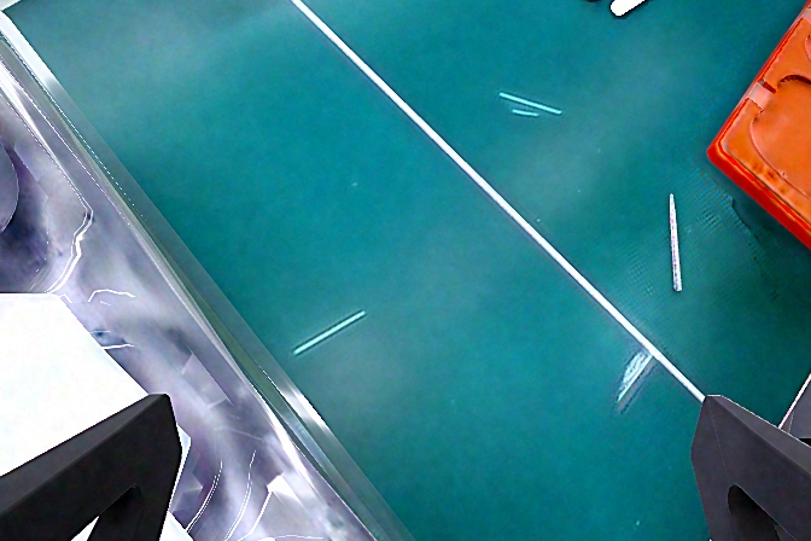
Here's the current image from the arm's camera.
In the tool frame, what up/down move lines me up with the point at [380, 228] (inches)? 2.5 in down
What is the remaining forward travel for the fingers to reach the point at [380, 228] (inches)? approx. 8.1 in
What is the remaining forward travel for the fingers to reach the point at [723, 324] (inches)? approx. 8.3 in
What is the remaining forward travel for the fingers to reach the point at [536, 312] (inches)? approx. 7.6 in
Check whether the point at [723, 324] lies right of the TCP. yes
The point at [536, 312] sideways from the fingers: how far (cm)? 4.6 cm right
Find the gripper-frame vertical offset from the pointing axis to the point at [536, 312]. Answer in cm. 10.6 cm down
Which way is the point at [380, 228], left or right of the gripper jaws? left
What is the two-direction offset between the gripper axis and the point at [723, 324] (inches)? 6.0 in right, then 5.0 in down
